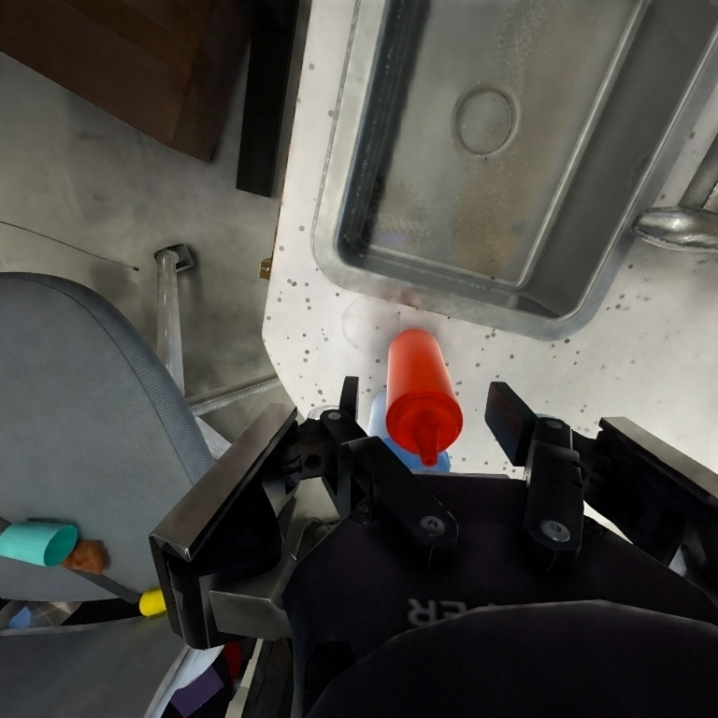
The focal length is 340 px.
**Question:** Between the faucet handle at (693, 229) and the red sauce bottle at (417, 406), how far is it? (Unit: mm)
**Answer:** ~163mm

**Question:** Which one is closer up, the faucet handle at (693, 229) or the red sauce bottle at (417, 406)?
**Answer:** the red sauce bottle

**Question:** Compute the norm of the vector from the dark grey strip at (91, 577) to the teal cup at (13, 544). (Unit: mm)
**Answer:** ~126mm

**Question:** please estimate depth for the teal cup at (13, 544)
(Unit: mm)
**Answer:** ~417mm

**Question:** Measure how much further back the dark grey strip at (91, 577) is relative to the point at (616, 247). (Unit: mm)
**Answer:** ~296mm

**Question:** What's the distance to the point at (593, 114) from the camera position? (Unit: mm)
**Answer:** ~235mm

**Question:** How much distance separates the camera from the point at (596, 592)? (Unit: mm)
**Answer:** ~64mm

